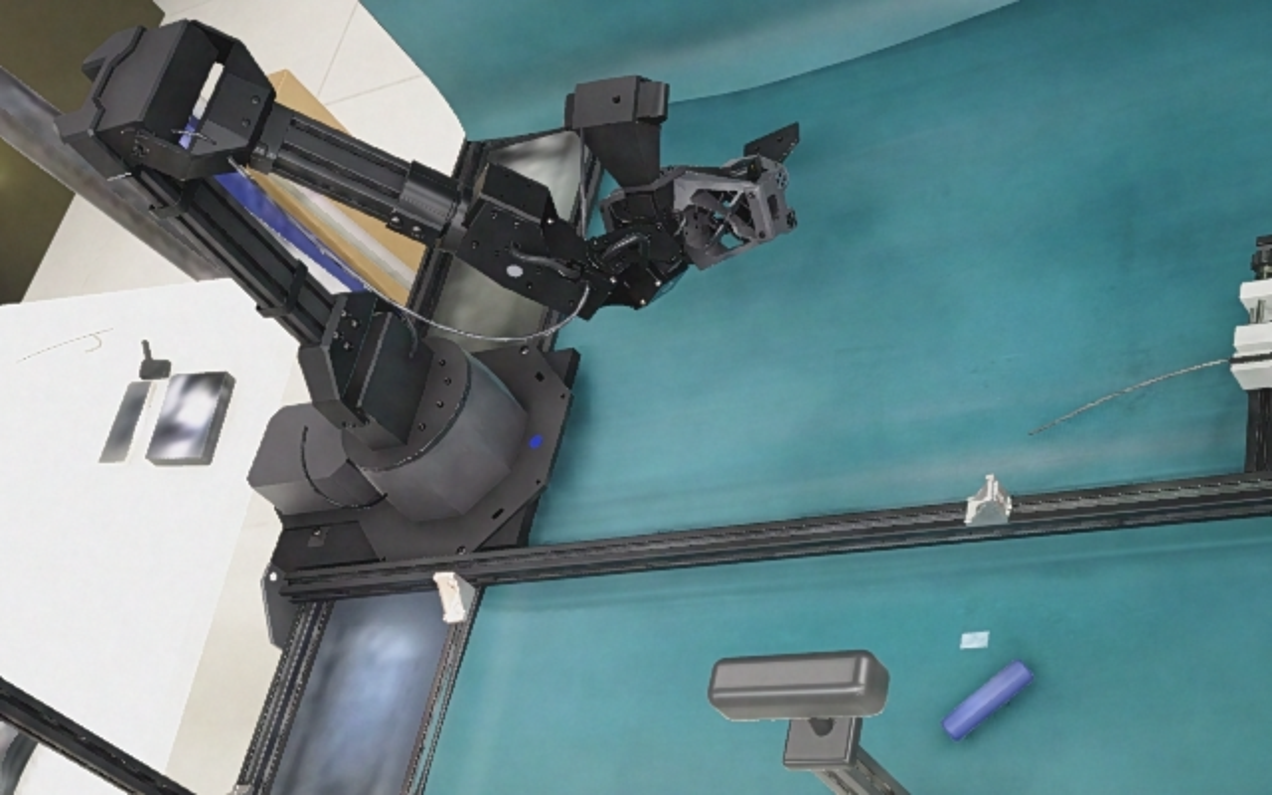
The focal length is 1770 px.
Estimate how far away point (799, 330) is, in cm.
134.2
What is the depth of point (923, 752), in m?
1.077
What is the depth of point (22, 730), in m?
1.210
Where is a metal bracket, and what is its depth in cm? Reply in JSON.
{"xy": [992, 509], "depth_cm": 108.2}
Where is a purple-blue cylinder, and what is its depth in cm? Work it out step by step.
Location: (1002, 690)
Endpoints: (946, 733), (1027, 667)
Span in the image = √((1027 - 946)² + (733 - 667)²) = 104 px
Actual span ≈ 6.2 cm
Distance from the camera = focal length × actual span / span in the image = 1770 × 6.2 / 104 = 105.5 cm
